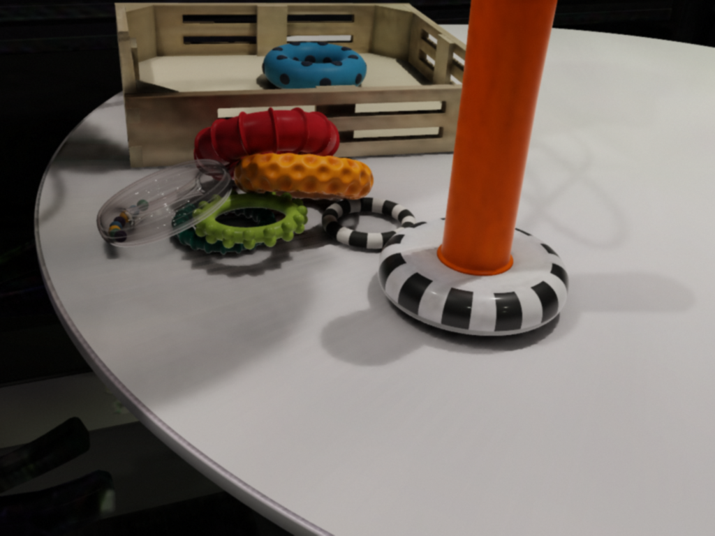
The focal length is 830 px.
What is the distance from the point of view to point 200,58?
828mm

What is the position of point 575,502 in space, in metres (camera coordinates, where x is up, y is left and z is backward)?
(-0.095, -0.088, -0.334)

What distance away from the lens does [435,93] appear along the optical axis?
625 mm

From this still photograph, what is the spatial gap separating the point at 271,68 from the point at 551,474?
0.507 m

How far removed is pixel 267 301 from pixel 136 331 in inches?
2.82

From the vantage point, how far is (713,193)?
618 millimetres

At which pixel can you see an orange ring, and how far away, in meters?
(342, 171), 0.493 meters

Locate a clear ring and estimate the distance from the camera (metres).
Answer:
(136, 225), 0.456 metres

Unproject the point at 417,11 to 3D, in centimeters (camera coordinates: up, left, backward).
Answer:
(26.1, -6.2, -84.3)

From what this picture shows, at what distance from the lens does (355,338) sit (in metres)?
0.425

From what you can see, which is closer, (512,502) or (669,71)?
(512,502)

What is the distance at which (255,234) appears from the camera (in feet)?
1.531

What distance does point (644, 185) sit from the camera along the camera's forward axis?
2.041 ft

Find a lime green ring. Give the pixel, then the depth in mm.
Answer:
(229, 237), 465 mm

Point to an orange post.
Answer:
(433, 280)

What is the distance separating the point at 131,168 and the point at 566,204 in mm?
311

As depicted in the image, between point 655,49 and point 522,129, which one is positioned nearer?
point 522,129

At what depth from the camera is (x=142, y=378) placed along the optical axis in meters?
0.386

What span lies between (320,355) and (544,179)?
0.938ft

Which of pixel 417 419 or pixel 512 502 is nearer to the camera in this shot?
pixel 512 502

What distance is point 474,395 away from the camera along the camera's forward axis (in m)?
0.391
